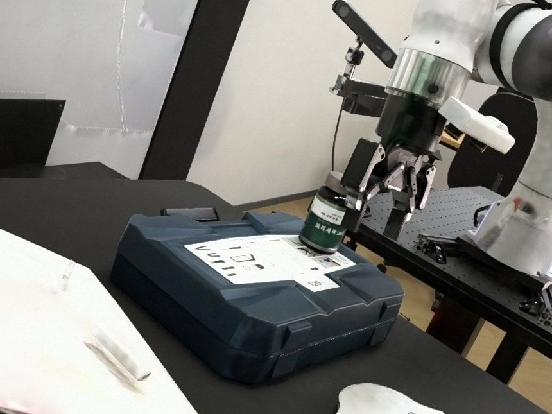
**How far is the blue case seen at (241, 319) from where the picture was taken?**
78.2 cm

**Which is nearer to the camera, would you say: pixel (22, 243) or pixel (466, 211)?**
pixel (22, 243)

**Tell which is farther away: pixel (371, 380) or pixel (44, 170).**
pixel (44, 170)

